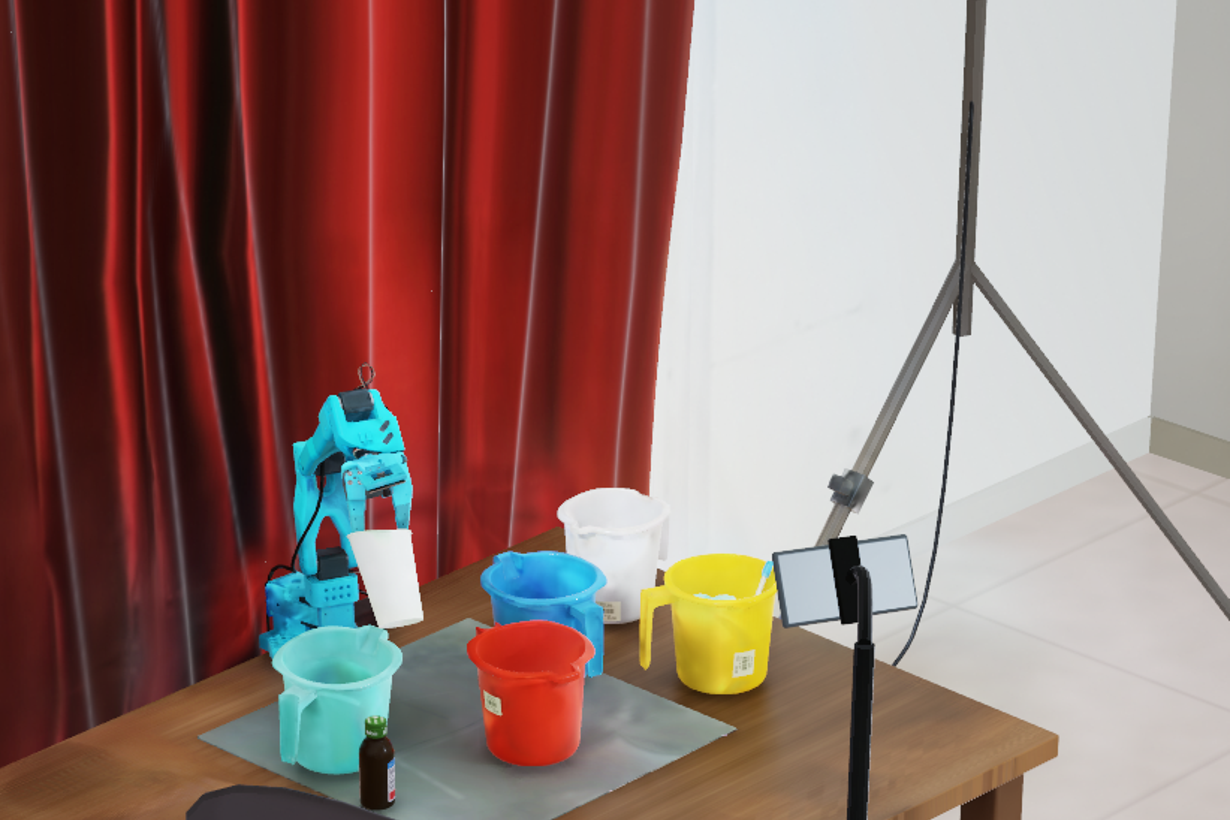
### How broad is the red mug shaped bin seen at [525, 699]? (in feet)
0.3

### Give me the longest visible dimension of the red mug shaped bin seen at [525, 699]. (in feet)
0.5

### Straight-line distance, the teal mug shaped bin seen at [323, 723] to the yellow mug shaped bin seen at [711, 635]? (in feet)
1.5

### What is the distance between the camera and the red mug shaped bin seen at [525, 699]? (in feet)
14.0

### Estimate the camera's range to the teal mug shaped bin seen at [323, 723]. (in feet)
14.0

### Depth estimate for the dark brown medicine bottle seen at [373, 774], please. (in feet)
13.8

